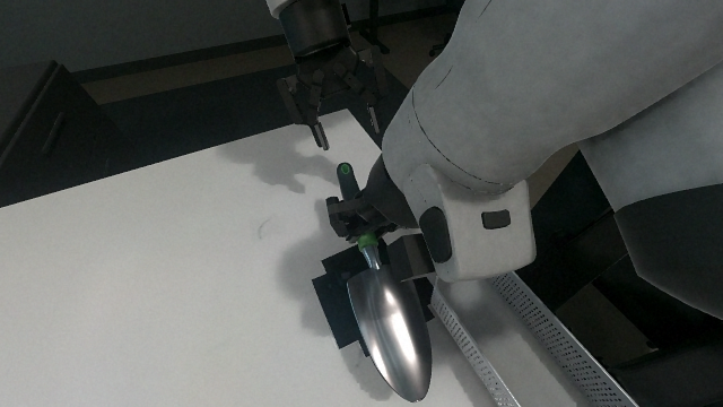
What's the camera depth reading for the spot at (x=142, y=277)? 0.400 m, roughly.
How far off is the spot at (x=109, y=326) from whoever took this picture? It's about 0.357 m away.
For this image, is the spot at (x=210, y=357) less than 0.2 m away from the camera? Return a boolean. False
Estimate the distance from the camera to the spot at (x=106, y=237). It's roughly 0.445 m from the lens.
Is the separation between the garden trowel @ (x=400, y=325) and the camera under 0.6 m? Return a boolean. True
Which is the more faraway one, the spot at (x=506, y=52) or the spot at (x=181, y=149)? That would be the spot at (x=181, y=149).
The garden trowel @ (x=400, y=325) from the spot at (x=106, y=237), distance? They're about 0.503 m apart.
distance camera the spot at (x=443, y=74) Around 0.128 m.
